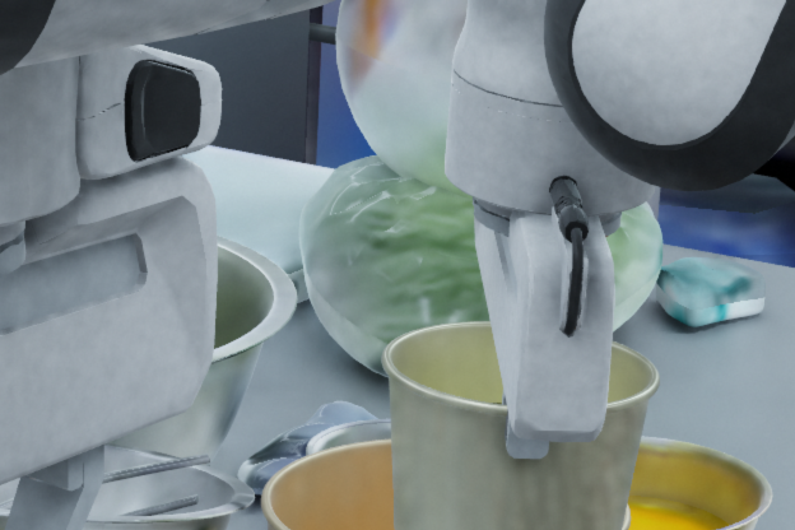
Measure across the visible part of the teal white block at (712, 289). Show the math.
Physical span ≈ 9.6 cm
Edges: (656, 294), (765, 286)
Span in the image = sqrt((765 - 656)^2 + (294 - 286)^2) = 109 px
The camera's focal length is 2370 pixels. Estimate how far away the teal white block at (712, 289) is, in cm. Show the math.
Depth = focal length * physical span / span in the image = 2370 * 9.6 / 109 = 208.7 cm
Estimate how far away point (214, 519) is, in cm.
130.5
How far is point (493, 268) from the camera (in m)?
1.013
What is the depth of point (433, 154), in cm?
190.8
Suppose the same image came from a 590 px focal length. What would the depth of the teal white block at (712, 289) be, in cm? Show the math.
Depth = focal length * physical span / span in the image = 590 * 9.6 / 109 = 52.0 cm
